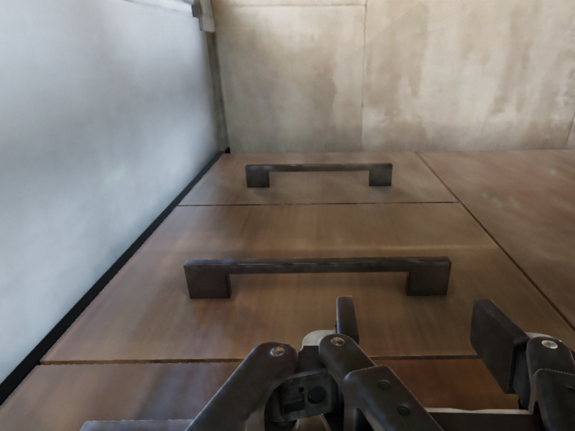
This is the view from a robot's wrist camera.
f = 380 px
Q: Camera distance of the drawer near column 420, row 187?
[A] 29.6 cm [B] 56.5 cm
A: [B]
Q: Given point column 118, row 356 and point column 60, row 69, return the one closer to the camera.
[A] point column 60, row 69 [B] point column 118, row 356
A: [B]
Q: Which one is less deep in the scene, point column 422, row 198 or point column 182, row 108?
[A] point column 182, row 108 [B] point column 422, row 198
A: [B]
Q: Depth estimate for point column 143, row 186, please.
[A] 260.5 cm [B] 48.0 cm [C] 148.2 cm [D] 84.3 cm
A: [B]
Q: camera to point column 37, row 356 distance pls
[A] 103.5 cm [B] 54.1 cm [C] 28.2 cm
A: [C]
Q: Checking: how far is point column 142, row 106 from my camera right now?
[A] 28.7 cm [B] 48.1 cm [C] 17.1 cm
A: [B]
